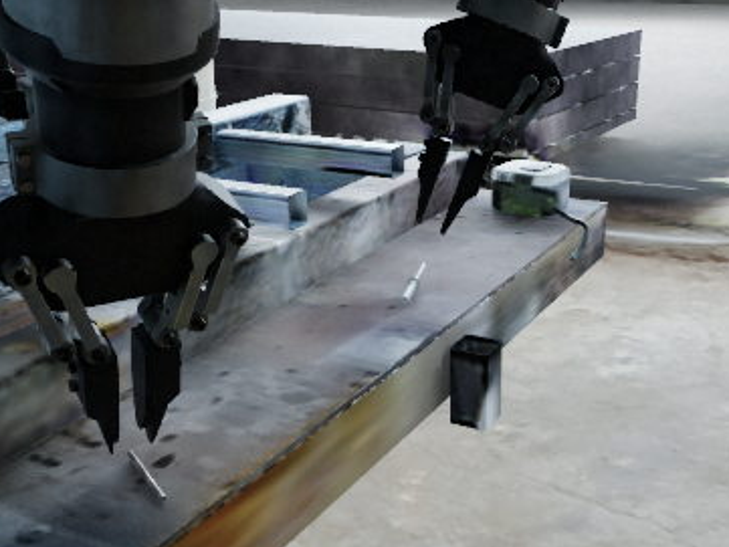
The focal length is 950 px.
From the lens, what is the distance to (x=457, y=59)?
58.7 cm

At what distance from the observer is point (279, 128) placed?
816 millimetres

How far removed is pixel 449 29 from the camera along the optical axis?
23.17 inches

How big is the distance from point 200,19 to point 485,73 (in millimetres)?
318

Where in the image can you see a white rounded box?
(524, 188)

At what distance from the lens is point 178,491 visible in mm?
403

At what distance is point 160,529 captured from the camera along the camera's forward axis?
377 millimetres

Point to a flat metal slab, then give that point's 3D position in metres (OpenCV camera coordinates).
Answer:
(13, 533), at (-0.137, 0.102, 0.380)

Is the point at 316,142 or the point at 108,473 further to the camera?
the point at 316,142

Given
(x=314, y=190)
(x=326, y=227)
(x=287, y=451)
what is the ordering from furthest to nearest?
(x=314, y=190)
(x=326, y=227)
(x=287, y=451)

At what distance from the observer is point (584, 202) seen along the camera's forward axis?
31.77 inches

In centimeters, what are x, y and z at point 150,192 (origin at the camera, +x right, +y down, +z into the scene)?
(-7.1, -2.7, 32.8)

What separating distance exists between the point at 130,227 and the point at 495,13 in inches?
11.97

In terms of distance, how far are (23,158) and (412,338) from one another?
27.3cm

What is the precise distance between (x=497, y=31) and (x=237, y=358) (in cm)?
25.1

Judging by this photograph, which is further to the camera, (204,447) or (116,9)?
(204,447)

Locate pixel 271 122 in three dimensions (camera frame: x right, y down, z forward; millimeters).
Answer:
(-75, -125, 805)

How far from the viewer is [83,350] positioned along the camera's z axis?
1.228 ft

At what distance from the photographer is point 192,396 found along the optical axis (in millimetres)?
487
